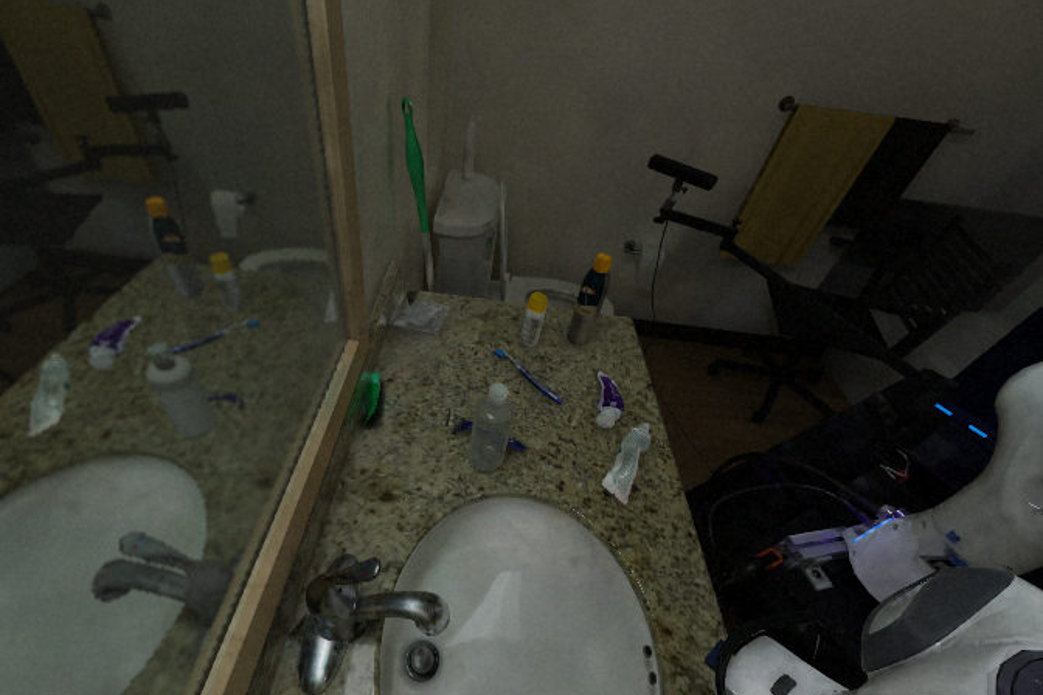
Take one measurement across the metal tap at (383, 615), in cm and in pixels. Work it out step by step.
True span ≈ 16.5 cm
Opposite edges: (299, 658), (429, 592)
Span in the image = √((429 − 299)² + (658 − 592)²) = 146 px
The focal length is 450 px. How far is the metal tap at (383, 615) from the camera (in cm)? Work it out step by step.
Distance = focal length × true span ÷ span in the image = 450 × 16.5 ÷ 146 = 50.9 cm
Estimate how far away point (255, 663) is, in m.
0.437
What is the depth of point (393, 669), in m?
0.646
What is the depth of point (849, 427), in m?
1.055
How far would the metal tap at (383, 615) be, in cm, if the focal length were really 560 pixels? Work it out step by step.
Distance = focal length × true span ÷ span in the image = 560 × 16.5 ÷ 146 = 63.3 cm
